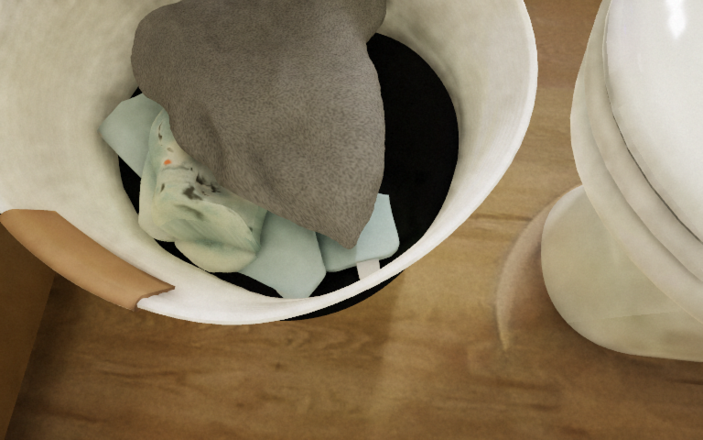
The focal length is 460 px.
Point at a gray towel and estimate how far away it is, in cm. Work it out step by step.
Location: (308, 119)
Edges: (169, 123), (385, 124)
Apparent span = sqrt((385 - 169)^2 + (124 - 123)^2) = 216 px
True span ≈ 17.7 cm
Distance = focal length * true span / apparent span = 460 * 17.7 / 216 = 37.7 cm
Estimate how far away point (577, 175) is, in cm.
64.8
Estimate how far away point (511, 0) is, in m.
0.329
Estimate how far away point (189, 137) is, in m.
0.378
